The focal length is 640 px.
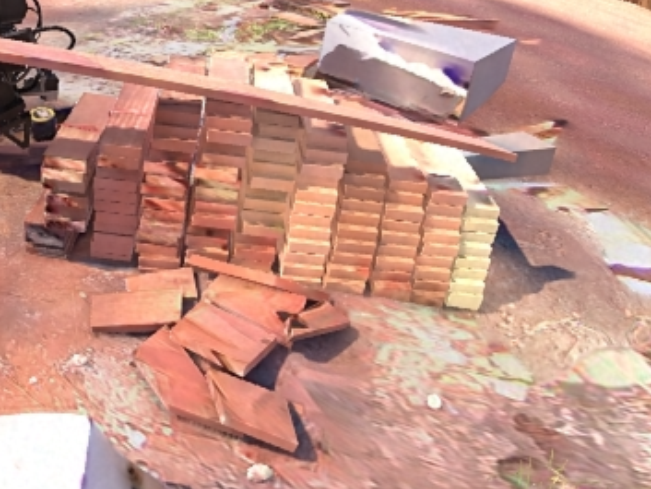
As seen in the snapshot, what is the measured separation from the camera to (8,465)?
1.663 ft

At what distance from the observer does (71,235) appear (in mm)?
959

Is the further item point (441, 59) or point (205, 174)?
point (441, 59)

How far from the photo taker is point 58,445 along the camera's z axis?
1.781ft

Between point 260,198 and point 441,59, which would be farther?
point 441,59

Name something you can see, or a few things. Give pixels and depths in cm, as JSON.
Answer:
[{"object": "long plank", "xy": [187, 83], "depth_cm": 82.4}, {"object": "orange wood offcut", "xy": [161, 305], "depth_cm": 85.5}]

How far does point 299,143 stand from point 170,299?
32.1cm

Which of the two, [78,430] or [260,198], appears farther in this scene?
[260,198]

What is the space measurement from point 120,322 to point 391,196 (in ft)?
1.483

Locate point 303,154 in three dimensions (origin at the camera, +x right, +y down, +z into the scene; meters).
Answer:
(-0.033, -0.136, 0.957)

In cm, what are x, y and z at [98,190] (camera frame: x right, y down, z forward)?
(-33.2, -7.7, 88.8)

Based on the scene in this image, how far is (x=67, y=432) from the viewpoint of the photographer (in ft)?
1.832

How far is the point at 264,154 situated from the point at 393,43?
3.041 ft

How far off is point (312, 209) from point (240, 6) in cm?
191.9

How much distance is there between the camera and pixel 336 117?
0.903 meters

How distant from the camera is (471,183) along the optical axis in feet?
3.647

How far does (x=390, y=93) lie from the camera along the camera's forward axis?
1767 millimetres

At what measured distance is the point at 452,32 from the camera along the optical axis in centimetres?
204.8
